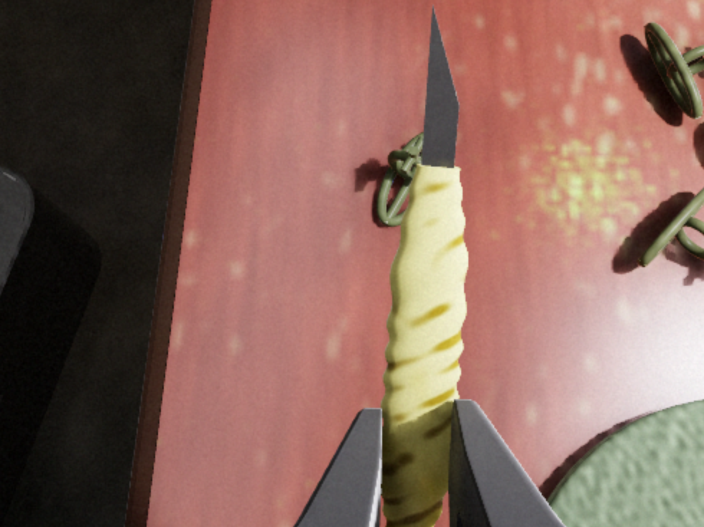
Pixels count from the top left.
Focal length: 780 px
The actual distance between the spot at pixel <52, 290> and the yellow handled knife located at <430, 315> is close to 79.6 cm.
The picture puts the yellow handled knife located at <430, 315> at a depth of 10.4 cm.
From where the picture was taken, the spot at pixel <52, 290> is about 83.1 cm away.
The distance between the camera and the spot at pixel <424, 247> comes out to 10.1 cm.
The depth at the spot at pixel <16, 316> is 77.4 cm.
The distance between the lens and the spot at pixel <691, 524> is 17.4 cm.
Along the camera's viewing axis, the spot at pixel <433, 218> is 10.0 cm out.
